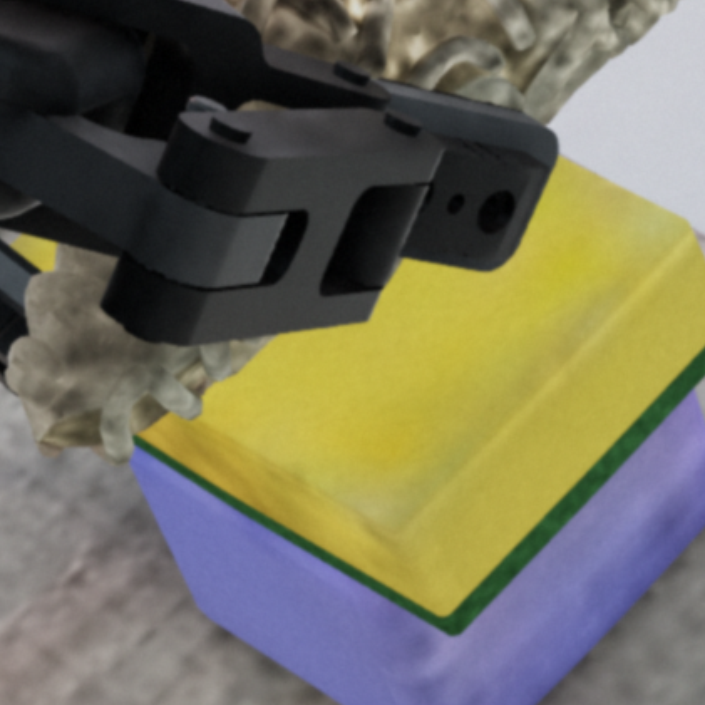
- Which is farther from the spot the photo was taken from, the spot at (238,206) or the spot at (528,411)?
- the spot at (528,411)
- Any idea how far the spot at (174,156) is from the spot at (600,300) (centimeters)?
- ~16 cm
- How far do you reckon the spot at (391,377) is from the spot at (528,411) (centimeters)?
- ~2 cm
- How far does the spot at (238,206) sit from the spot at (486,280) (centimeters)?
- ~16 cm
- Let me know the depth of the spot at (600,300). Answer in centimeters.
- ~60 cm
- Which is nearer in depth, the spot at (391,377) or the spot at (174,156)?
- the spot at (174,156)
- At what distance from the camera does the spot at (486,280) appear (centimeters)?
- ~61 cm
